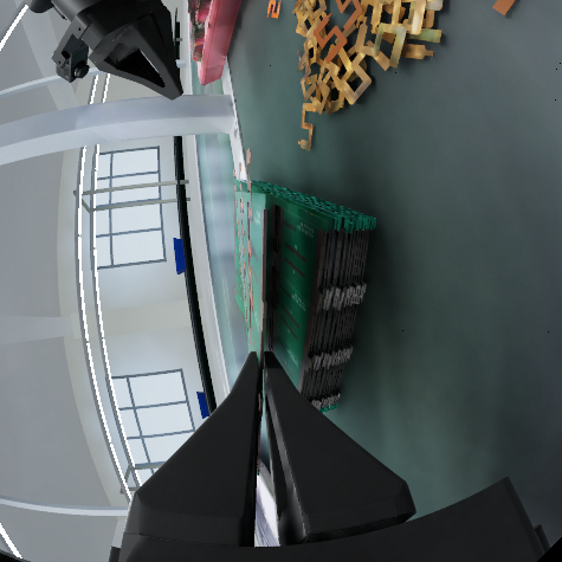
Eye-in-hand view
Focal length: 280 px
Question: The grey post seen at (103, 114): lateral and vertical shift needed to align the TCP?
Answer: Left 17.1 centimetres and up 12.4 centimetres.

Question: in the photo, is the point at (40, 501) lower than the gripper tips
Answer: Yes.

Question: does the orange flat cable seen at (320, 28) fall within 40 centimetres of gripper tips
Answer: Yes.

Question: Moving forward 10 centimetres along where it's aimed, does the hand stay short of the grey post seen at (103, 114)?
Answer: Yes.

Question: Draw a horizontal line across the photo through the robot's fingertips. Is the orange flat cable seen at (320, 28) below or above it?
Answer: Above.

